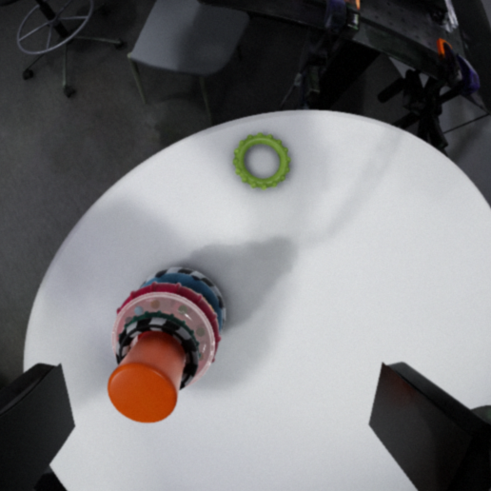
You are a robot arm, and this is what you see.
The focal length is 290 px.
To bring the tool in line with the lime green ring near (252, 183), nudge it right.
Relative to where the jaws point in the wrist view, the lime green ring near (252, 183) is 9.7 cm up.
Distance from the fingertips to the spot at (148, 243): 26.9 cm.
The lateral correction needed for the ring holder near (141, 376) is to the left.
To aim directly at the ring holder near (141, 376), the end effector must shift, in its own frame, down.
